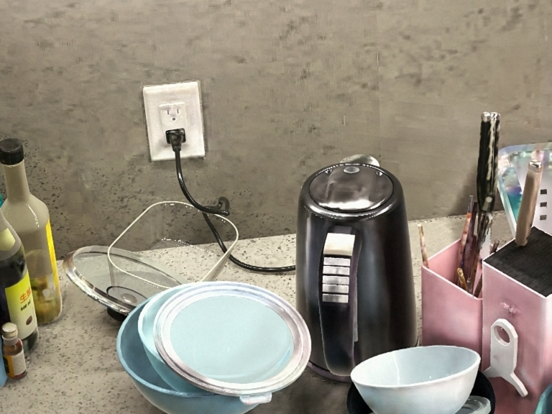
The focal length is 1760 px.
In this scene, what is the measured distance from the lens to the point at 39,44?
221.8cm

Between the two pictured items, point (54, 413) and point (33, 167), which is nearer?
point (54, 413)

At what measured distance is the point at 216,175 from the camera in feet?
7.764

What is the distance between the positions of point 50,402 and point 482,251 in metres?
0.566

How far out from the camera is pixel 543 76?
2333 mm

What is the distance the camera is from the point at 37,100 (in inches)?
89.19

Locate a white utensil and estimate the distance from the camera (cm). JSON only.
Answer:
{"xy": [506, 363], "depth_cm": 202.0}

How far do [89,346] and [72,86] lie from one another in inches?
13.20

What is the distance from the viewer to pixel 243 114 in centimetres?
231.4

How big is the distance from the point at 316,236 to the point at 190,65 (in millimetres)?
323

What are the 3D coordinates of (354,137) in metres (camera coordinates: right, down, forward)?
(0.106, -0.093, 2.356)

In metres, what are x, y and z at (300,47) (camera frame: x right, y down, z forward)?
(0.031, -0.206, 2.264)

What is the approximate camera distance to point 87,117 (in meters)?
2.289

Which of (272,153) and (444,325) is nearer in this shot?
(444,325)

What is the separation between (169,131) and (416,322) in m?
0.411

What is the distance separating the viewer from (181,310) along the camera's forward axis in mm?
2116

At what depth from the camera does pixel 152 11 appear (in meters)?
2.209

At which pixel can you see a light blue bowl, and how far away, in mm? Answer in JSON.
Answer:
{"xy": [445, 369], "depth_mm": 2083}

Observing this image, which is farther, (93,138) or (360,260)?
(93,138)
